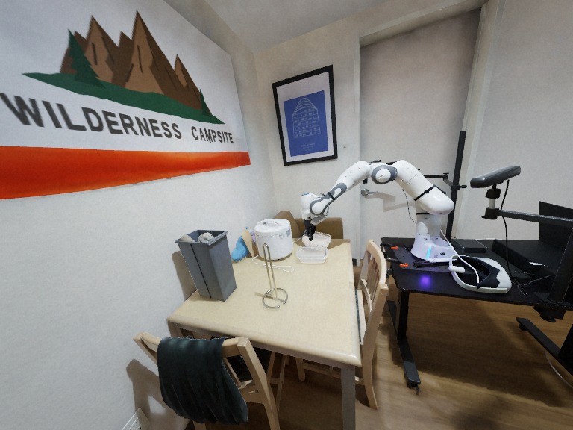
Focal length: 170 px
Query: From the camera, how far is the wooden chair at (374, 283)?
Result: 998 millimeters, roughly.
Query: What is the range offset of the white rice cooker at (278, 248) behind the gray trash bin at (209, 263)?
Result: The white rice cooker at (278, 248) sits 332 millimeters further back.
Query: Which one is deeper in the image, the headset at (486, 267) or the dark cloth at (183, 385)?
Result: The headset is the more distant one.
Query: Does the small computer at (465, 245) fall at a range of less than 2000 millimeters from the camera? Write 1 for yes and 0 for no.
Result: 1
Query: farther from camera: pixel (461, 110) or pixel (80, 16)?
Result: That's pixel (461, 110).
